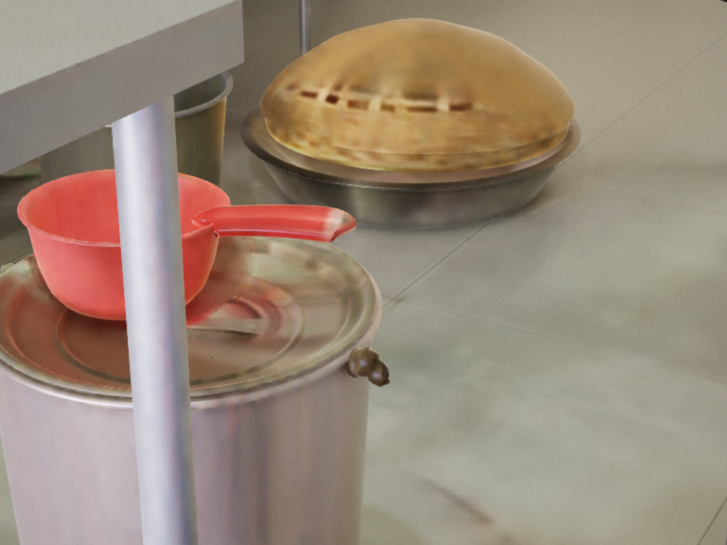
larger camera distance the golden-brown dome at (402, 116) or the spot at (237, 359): The golden-brown dome at (402, 116).
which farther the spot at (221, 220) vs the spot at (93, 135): The spot at (93, 135).
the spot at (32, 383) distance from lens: 109 centimeters.
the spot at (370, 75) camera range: 247 centimeters.
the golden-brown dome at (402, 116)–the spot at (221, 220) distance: 124 centimeters.
